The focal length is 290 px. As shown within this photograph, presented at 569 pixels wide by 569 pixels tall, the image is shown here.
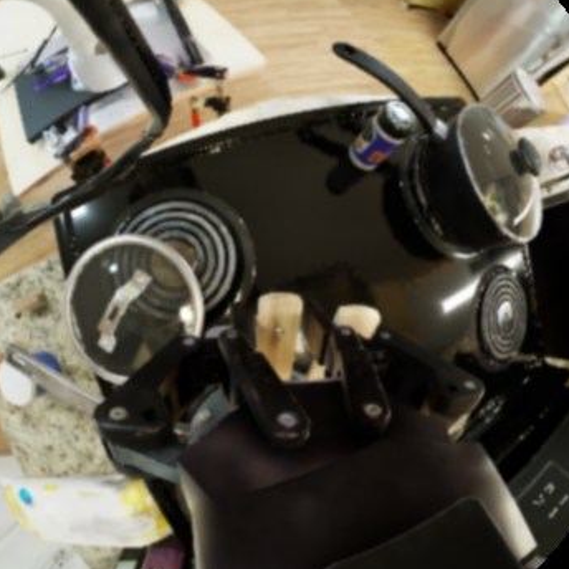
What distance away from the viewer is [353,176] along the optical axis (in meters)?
0.376

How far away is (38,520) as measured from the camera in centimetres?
24.5

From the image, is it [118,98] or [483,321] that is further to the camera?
[118,98]

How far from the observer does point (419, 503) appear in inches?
1.27

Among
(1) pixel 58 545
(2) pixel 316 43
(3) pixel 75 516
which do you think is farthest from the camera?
(2) pixel 316 43

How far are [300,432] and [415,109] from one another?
0.383 metres

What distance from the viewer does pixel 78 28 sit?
259mm

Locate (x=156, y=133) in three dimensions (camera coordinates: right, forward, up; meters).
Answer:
(-0.037, 0.073, 0.046)

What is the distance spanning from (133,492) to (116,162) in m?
0.428

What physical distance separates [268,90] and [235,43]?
2.984ft

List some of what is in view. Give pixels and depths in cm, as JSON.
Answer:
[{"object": "black saucepan", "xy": [470, 212], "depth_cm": 32.3}, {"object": "white plastic bag", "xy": [109, 503], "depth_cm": 28.0}, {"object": "glass lid", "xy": [500, 169], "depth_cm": 28.8}]

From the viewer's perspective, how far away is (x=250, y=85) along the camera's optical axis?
4.307 ft

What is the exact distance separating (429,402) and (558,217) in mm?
593

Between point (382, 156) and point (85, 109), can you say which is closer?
point (382, 156)

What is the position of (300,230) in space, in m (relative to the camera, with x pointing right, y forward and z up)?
(0.020, 0.356, 0.065)

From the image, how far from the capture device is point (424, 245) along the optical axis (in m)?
0.394

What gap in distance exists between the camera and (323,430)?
77 mm

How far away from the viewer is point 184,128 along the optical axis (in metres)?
1.229
